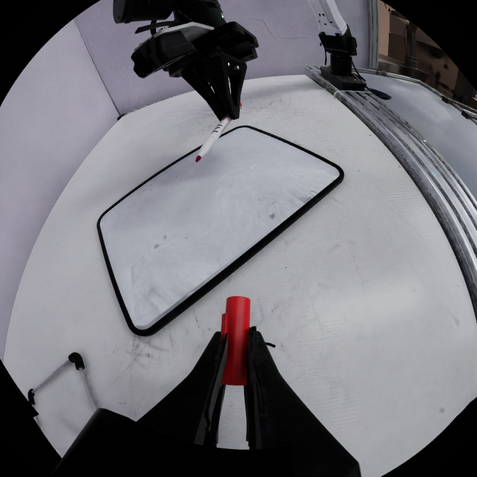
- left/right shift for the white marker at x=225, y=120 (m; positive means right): -0.019
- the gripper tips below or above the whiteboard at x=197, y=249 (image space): below
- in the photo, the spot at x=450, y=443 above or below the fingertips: below
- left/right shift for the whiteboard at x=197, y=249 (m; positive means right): -0.043
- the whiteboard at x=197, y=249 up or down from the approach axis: down
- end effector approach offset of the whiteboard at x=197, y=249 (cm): 11.5
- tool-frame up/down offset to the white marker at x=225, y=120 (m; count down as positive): -0.116
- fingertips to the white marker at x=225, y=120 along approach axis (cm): 17.3
